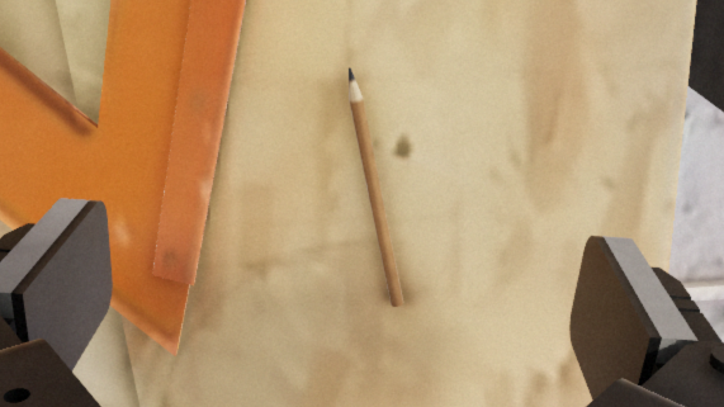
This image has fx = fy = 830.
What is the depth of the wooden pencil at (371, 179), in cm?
45.6
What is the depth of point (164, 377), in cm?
49.8
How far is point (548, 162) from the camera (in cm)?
43.4
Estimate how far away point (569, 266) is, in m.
0.458
